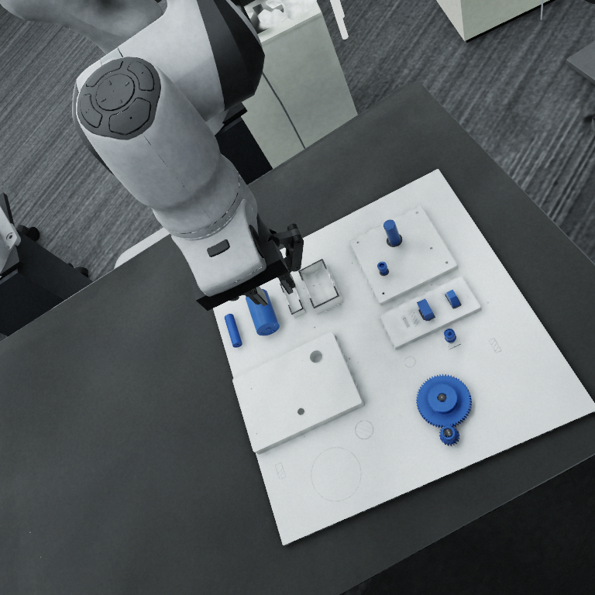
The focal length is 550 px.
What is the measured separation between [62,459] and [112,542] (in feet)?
0.514

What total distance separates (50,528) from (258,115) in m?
1.167

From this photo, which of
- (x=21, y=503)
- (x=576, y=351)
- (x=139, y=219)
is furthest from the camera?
(x=139, y=219)

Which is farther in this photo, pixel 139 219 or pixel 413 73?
pixel 139 219

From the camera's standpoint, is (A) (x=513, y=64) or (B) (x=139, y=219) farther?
(B) (x=139, y=219)

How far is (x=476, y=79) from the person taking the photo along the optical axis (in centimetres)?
178.7

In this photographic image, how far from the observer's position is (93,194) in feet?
7.211

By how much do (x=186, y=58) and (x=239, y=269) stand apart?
0.613 feet

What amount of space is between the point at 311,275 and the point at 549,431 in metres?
0.361

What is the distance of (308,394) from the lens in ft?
2.285

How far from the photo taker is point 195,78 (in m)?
0.481

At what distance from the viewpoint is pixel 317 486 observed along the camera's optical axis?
2.159 feet

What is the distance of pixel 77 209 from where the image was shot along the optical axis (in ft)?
7.191

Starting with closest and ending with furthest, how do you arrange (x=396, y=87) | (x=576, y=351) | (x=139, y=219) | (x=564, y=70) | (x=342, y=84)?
(x=576, y=351) → (x=342, y=84) → (x=564, y=70) → (x=396, y=87) → (x=139, y=219)

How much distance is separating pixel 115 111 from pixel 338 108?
4.235 feet

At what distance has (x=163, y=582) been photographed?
680 millimetres

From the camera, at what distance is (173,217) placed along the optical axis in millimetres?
486

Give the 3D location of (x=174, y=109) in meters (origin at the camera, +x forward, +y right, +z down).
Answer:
(0.414, -0.092, -0.141)

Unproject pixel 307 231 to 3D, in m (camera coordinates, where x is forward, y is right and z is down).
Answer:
(0.831, 0.015, -0.100)

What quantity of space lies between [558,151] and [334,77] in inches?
26.65

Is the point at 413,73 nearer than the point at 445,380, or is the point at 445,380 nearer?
the point at 445,380

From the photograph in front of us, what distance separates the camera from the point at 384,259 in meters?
0.747

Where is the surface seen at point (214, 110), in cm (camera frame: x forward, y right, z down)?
(51.5, -7.8, -17.5)
